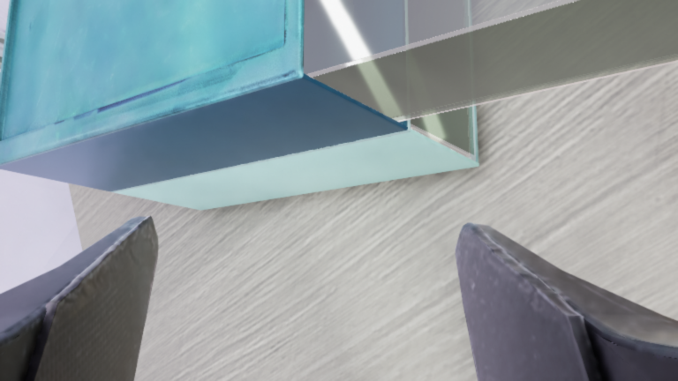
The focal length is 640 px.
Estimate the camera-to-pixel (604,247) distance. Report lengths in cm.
About 31.9 cm.

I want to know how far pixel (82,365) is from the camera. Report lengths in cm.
About 10.4 cm.

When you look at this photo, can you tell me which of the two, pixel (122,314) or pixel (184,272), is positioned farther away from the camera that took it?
Pixel (184,272).

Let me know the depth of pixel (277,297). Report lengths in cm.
About 43.8 cm.

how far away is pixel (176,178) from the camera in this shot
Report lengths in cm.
About 39.2 cm.

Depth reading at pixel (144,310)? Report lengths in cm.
About 14.3 cm.

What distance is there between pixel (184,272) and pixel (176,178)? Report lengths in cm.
About 13.0 cm.

